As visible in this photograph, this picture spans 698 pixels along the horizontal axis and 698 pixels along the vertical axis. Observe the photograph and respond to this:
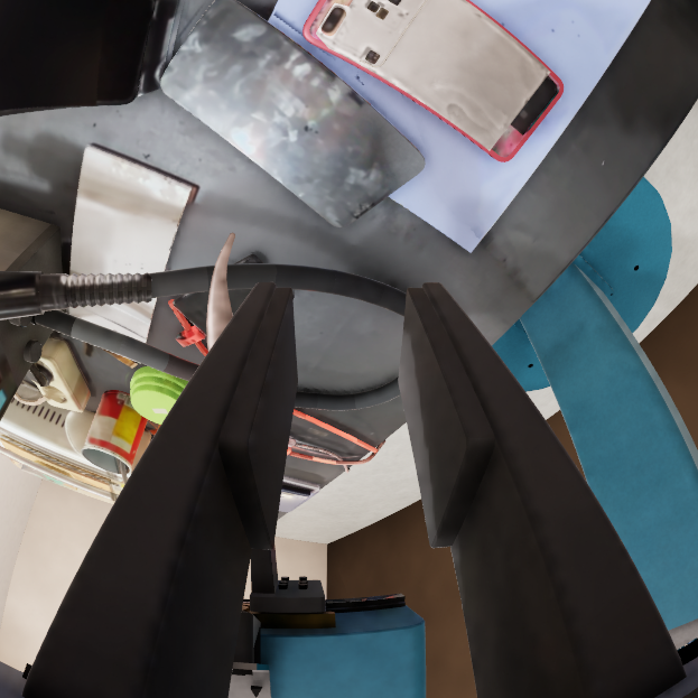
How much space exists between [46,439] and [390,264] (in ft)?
1.589

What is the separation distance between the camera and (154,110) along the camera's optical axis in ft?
0.591

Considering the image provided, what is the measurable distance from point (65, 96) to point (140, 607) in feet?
0.777

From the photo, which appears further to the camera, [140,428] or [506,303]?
[140,428]

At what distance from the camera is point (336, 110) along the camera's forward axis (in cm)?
18.1

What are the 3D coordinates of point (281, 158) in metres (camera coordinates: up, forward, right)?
(0.114, 0.201, -0.040)

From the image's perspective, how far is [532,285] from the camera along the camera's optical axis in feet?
0.970

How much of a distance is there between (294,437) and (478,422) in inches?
17.66

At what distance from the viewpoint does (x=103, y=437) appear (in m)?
0.351

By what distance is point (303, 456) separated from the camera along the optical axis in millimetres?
476

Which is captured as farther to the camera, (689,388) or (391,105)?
(689,388)

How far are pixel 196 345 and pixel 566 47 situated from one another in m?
0.381

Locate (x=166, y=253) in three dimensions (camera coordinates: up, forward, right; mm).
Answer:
(72, 255, -140)

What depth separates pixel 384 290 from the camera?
26.7cm

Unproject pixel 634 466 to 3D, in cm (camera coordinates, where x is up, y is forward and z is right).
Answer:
(-14.8, 34.2, 34.3)

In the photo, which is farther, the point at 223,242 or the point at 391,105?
the point at 223,242

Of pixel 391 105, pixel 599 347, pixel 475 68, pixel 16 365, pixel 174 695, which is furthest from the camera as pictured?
pixel 599 347

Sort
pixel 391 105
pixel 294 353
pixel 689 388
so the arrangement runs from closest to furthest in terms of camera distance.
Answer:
1. pixel 294 353
2. pixel 391 105
3. pixel 689 388

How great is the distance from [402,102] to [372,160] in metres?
0.041

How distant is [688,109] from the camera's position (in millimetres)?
163

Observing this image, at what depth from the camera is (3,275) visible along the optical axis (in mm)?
135

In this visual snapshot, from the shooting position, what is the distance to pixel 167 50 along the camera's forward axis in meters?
0.147

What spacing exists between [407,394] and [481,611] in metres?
0.042
